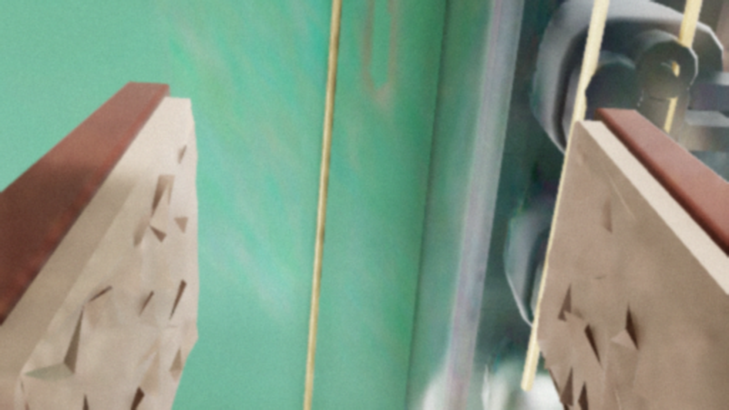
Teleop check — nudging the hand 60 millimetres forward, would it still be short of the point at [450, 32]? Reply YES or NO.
YES

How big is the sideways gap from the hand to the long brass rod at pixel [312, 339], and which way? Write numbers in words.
Left: fourteen millimetres

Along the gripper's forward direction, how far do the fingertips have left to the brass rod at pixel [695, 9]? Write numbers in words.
Seventy-six millimetres

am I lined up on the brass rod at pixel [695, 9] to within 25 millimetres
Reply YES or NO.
NO

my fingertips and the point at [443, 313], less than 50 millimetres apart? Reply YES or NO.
NO

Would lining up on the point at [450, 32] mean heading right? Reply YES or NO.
YES

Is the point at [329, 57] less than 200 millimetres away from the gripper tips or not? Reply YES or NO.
YES

